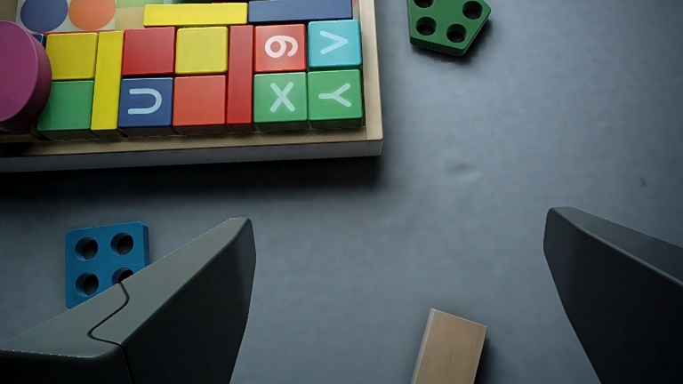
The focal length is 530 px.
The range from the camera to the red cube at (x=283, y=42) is 0.294 metres.
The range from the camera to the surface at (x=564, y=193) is 0.308 metres.
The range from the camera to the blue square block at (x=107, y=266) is 0.294 metres.
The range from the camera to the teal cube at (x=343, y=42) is 0.293 metres.
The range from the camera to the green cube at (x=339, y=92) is 0.287 metres.
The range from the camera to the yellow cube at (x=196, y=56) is 0.293 metres.
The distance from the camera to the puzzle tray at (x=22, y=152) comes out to 0.289 metres.
